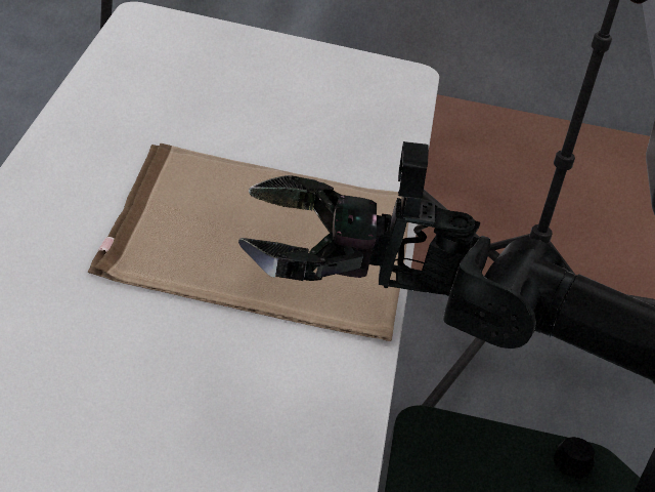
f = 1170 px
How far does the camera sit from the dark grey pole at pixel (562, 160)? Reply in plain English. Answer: Its depth is about 2.39 metres.
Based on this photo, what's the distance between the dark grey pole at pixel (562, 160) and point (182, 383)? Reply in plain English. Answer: They're about 1.26 metres apart.
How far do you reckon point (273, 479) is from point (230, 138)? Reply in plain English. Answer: Roughly 0.69 metres in a straight line.
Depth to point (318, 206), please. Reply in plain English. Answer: Depth: 1.36 metres.
